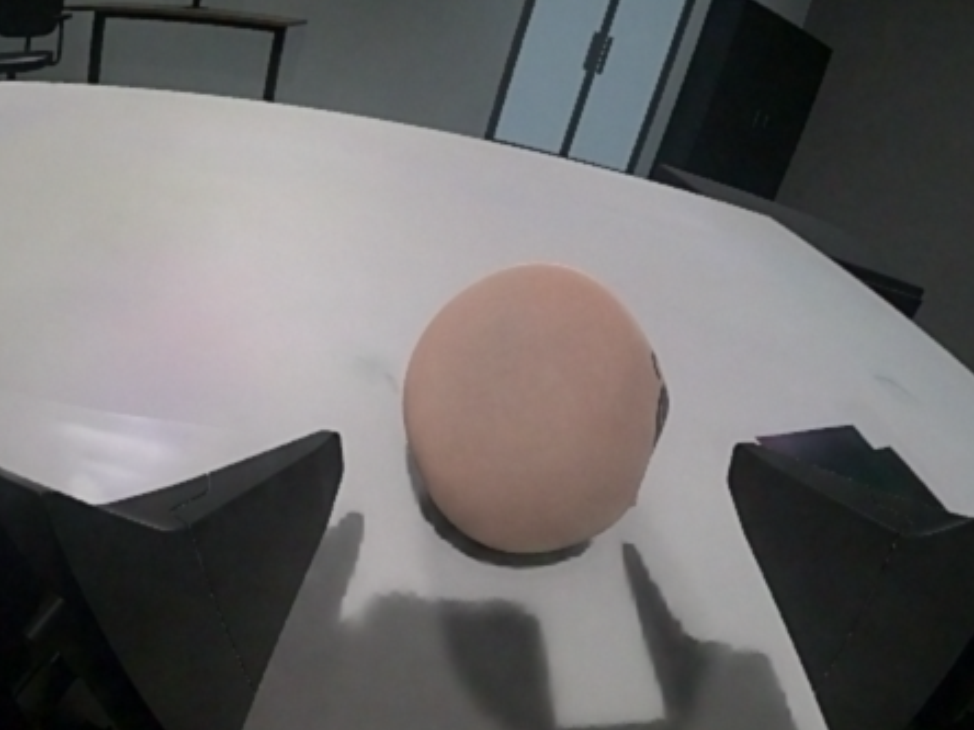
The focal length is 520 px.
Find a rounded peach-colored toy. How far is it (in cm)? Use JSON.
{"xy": [542, 365], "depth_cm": 12.2}
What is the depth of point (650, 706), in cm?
11.0
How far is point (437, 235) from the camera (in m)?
0.351
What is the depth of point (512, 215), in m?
0.433
